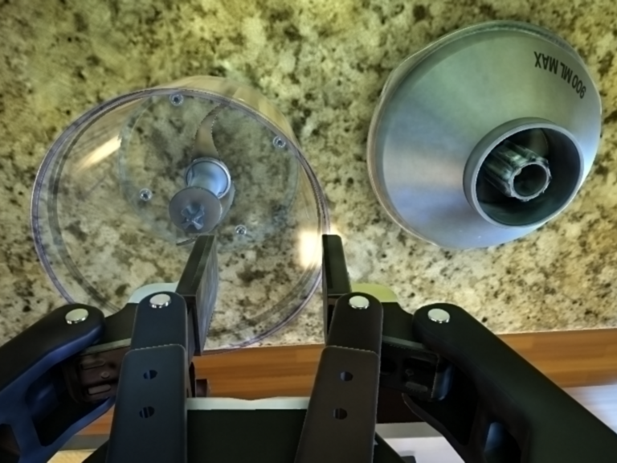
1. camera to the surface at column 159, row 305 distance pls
11.2 cm.
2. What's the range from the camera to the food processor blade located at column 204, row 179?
Roughly 26.1 cm.
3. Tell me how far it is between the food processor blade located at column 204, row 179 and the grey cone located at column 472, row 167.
That's roughly 14.3 cm.
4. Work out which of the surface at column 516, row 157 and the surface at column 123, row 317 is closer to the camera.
It's the surface at column 123, row 317.
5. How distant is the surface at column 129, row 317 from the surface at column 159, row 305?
approx 1.1 cm
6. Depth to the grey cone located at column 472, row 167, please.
22.9 cm, roughly.
